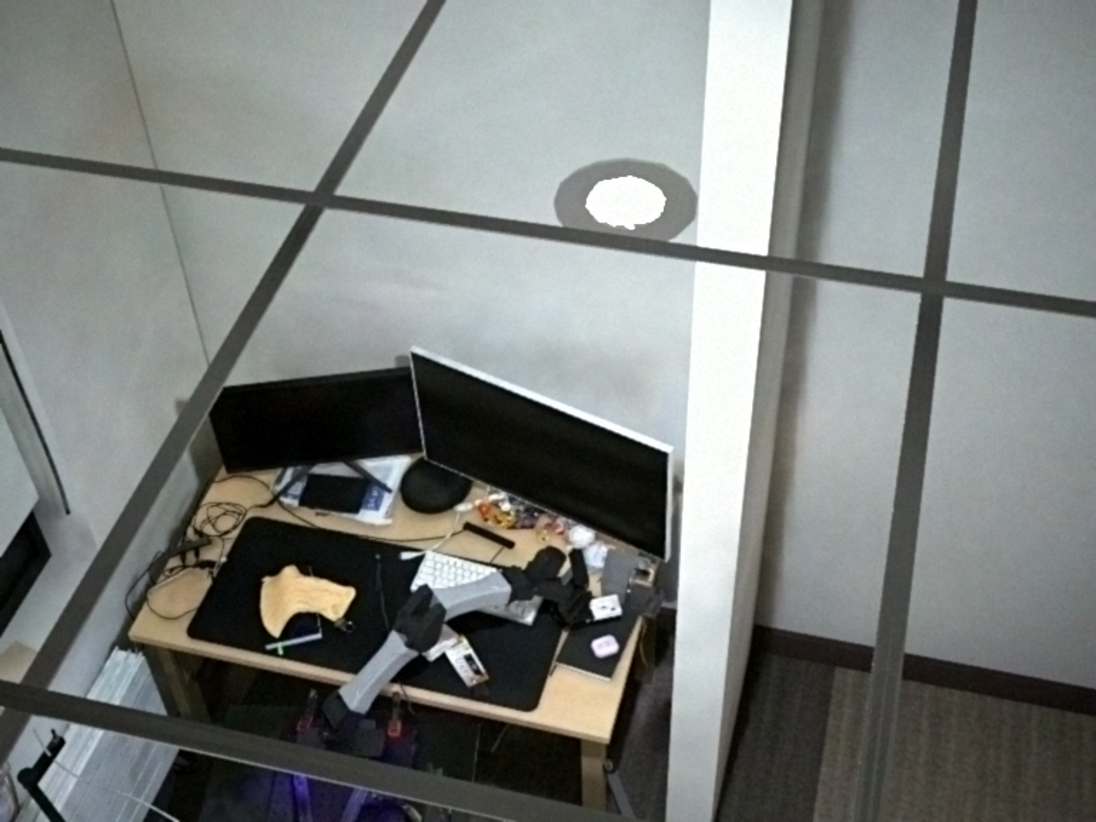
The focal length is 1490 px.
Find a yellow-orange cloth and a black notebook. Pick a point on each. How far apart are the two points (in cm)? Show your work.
Yellow-orange cloth: at (306, 597), depth ~ 365.0 cm
Black notebook: at (575, 660), depth ~ 356.3 cm
Gap across the image ~ 67.4 cm
Depth gap = 365.0 - 356.3 = 8.7 cm
Straight-line distance = sqrt(gap across the image**2 + depth gap**2) = sqrt(67.4**2 + 8.7**2) = 68.0 cm
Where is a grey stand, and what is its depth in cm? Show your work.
Position in the image: (612, 565)
Opposite edges: (602, 575), (661, 588)
Span in pixels = sqrt((661 - 602)**2 + (588 - 575)**2) = 60 px
Physical span ~ 15.7 cm
Distance from the camera = focal length * physical span / span in pixels = 1490 * 15.7 / 60 = 389.9 cm
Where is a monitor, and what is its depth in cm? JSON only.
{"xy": [541, 473], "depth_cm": 367.3}
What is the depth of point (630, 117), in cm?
326.5
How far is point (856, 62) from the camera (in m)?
3.027
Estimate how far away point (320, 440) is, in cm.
383.2
